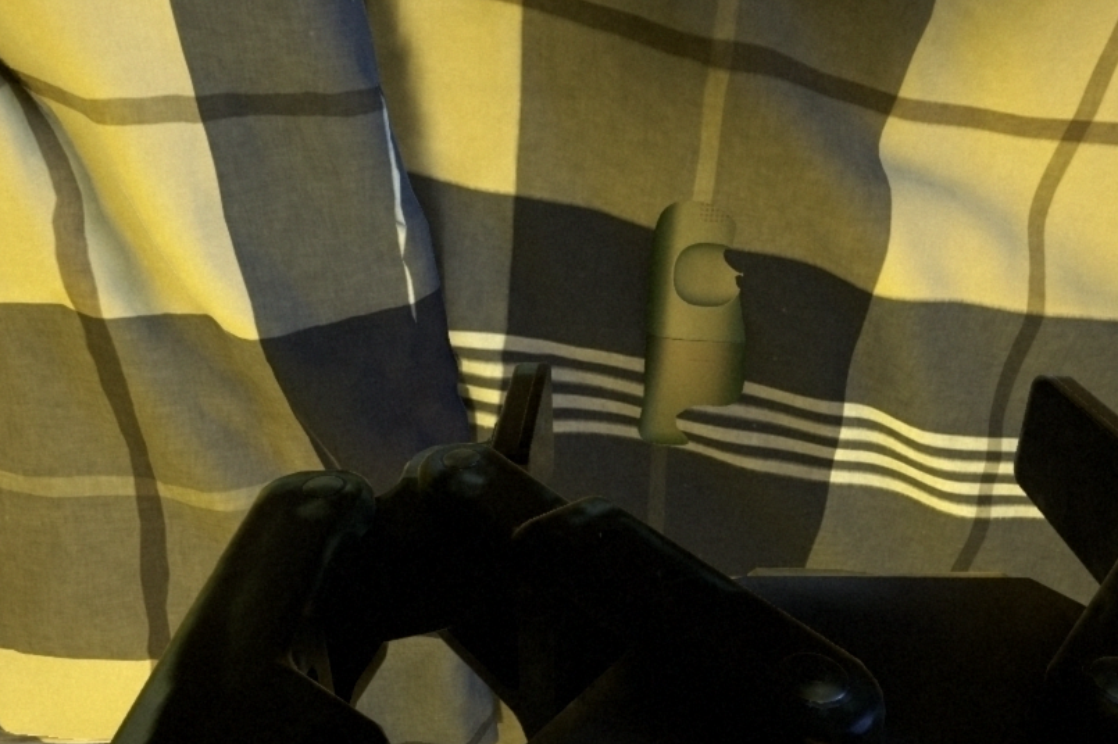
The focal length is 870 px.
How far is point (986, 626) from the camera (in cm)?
8.9
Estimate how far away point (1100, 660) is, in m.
0.074
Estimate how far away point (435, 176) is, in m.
0.353
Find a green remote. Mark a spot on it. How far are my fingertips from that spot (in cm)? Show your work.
Where the fingertips would meet: pixel (776, 388), depth ≈ 17.1 cm
Green remote: pixel (706, 335), depth ≈ 36.5 cm
Ahead = object depth − fingertip depth = 36.5 − 17.1 = 19.4 cm
Right of the fingertips ≈ 0.8 cm
Down from the fingertips ≈ -2.1 cm
Straight-line distance = √(ahead² + right² + down²) = √(19.4² + 0.8² + (-2.1)²) = 19.5 cm
